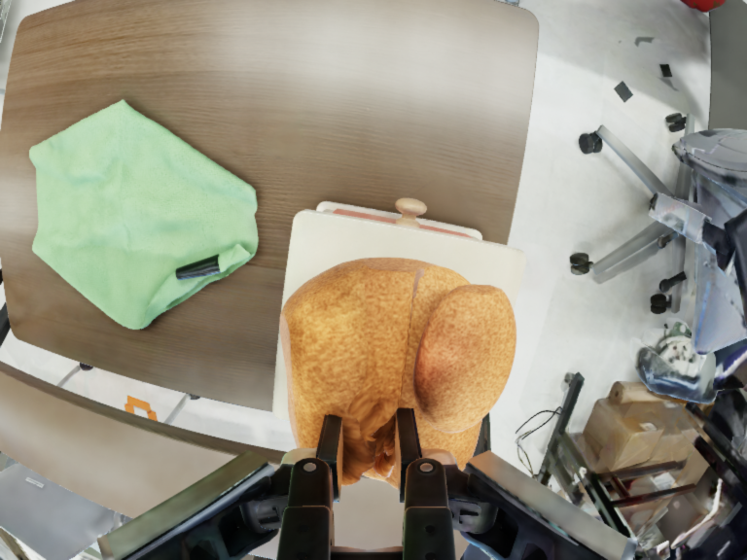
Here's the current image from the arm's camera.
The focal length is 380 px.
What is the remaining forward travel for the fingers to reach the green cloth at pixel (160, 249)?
19.7 cm.
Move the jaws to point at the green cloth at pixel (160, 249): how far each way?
20.9 cm left and 5.4 cm up.
